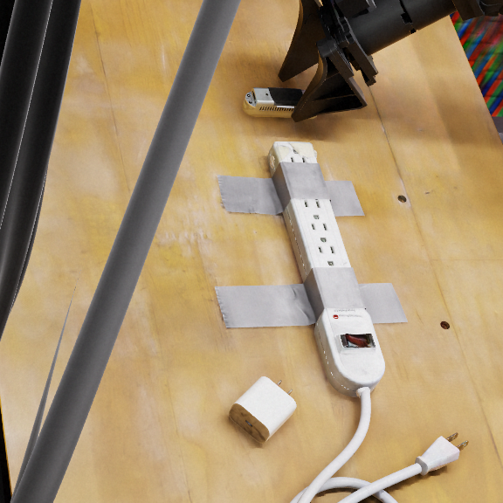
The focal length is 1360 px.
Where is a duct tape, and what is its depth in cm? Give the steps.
Location: (383, 306)
Opposite edges: (310, 270), (311, 323)
Apparent span = sqrt((311 - 310)^2 + (323 - 270)^2) = 53 px
True span ≈ 5.1 cm
Distance = focal length * true span / apparent span = 1360 * 5.1 / 53 = 130.9 cm
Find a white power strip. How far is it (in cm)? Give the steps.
Location: (358, 373)
Opposite edges: (336, 308), (362, 391)
Apparent span = sqrt((362 - 336)^2 + (391 - 308)^2) = 87 px
True span ≈ 8.5 cm
Distance = focal length * true span / apparent span = 1360 * 8.5 / 87 = 132.9 cm
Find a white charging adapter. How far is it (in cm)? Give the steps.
Location: (262, 416)
Opposite edges: (243, 429), (281, 389)
Apparent span = sqrt((281 - 243)^2 + (429 - 389)^2) = 55 px
True span ≈ 4.9 cm
Distance = focal length * true span / apparent span = 1360 * 4.9 / 55 = 121.2 cm
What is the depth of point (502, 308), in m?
1.37
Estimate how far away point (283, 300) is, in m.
1.30
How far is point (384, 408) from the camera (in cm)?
125.2
